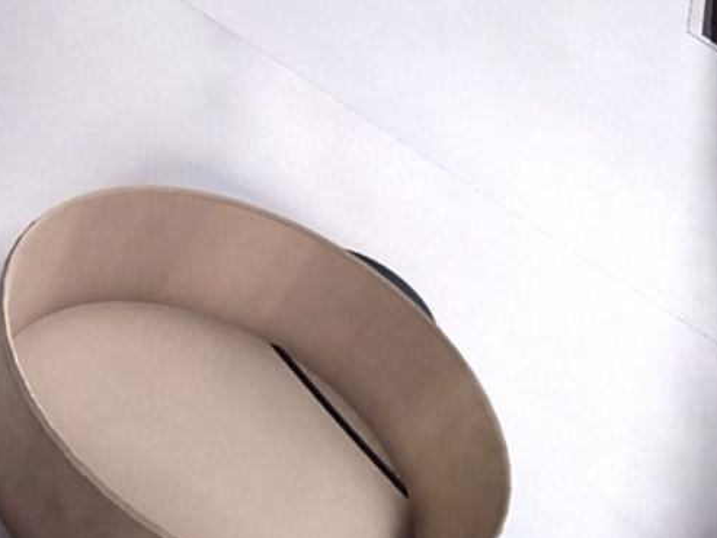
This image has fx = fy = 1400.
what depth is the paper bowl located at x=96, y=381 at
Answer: Roughly 490 mm from the viewpoint.
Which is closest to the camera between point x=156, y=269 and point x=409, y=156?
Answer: Point x=156, y=269 is the nearer one.
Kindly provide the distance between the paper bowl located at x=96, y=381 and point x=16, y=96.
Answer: Around 173 mm.
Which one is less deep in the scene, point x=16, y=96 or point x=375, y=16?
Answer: Going with point x=16, y=96.
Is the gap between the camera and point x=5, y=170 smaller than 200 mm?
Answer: No.
